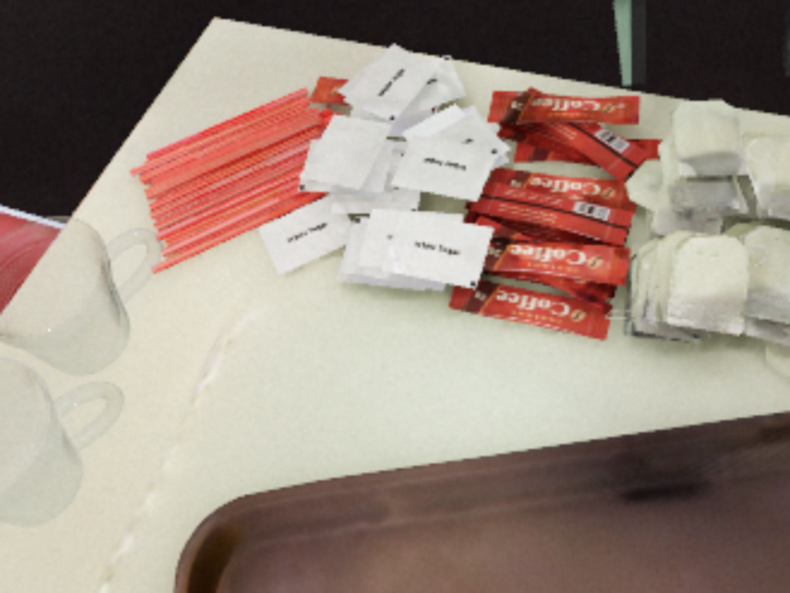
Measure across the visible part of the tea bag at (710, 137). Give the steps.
True size ≈ 3.8 cm
Endpoints: (674, 139), (741, 136)
Size in the image = √((741 - 674)² + (139 - 136)²) = 67 px
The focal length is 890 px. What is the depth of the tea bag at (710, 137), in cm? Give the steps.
Distance from the camera = focal length · true size / size in the image = 890 · 3.8 / 67 = 50.5 cm
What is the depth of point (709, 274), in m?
0.47
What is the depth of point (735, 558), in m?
0.43
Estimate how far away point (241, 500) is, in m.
0.47
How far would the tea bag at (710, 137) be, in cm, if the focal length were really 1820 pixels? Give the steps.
Distance from the camera = focal length · true size / size in the image = 1820 · 3.8 / 67 = 103.2 cm
